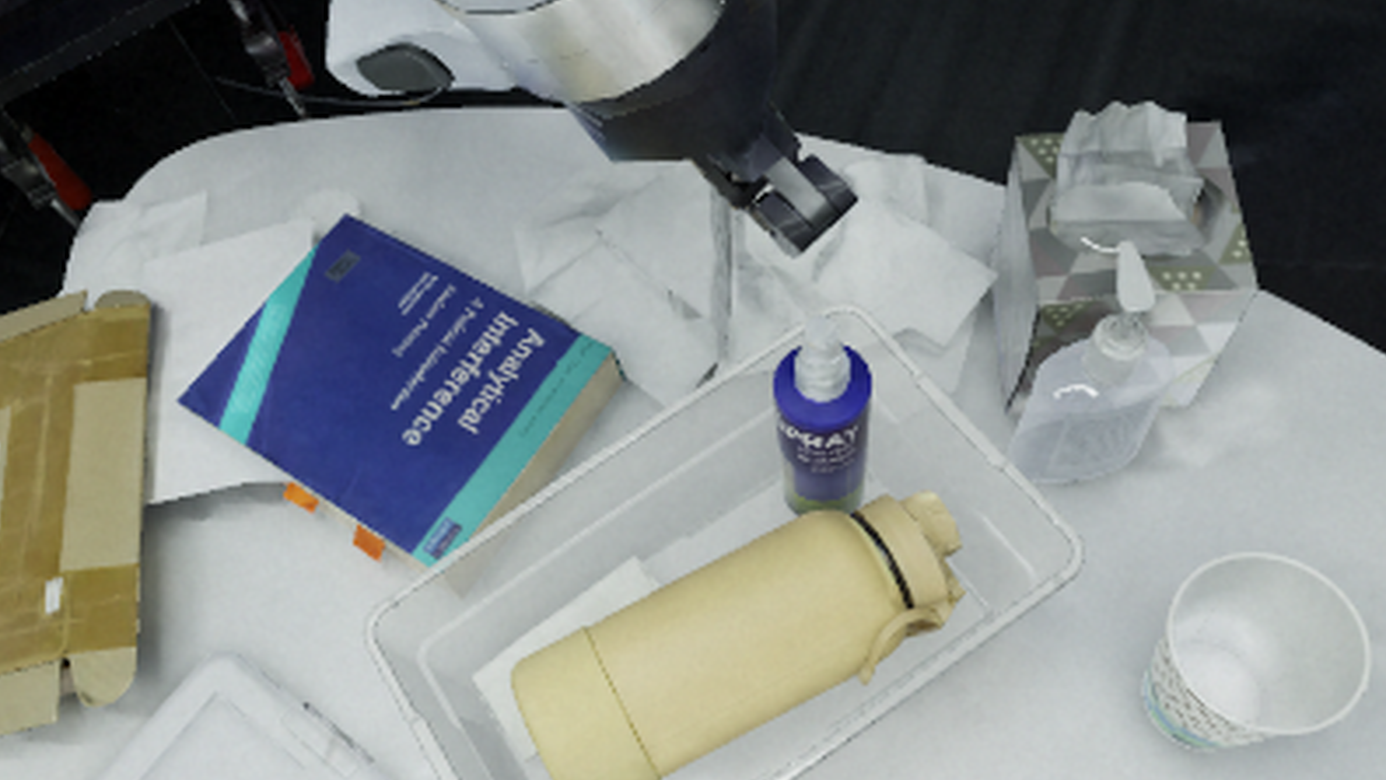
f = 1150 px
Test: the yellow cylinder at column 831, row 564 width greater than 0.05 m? yes
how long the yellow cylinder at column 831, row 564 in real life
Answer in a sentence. It's about 0.211 m long.
